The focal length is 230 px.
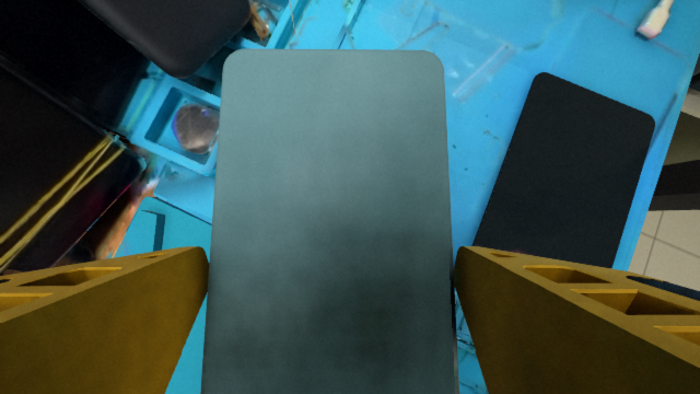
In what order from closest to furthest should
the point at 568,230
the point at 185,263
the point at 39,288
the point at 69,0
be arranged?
the point at 39,288 → the point at 185,263 → the point at 69,0 → the point at 568,230

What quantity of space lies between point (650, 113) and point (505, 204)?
0.387 feet

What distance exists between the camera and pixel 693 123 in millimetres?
854

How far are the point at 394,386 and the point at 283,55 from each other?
0.367ft

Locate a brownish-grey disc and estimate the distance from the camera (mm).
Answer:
(196, 135), 138 mm

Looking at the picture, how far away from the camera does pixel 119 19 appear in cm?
9.8

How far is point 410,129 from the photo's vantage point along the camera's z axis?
0.251 feet

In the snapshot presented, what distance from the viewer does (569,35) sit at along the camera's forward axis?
153 mm

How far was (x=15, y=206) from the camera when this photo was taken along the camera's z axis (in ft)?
0.34

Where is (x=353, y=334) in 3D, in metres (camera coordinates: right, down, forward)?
(0.001, 0.042, 0.069)

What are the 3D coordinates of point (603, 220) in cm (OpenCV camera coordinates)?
(15.3, 1.4, 13.8)

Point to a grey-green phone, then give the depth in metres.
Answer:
[358,172], 0.075 metres

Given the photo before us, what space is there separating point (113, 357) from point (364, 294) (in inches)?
2.24

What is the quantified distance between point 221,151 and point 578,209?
193 mm

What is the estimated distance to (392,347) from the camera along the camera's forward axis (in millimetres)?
69

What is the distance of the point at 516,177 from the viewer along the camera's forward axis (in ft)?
0.46

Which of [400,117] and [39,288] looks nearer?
[39,288]

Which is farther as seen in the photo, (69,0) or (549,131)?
(549,131)

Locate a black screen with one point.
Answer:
[561,136]

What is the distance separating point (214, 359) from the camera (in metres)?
0.07
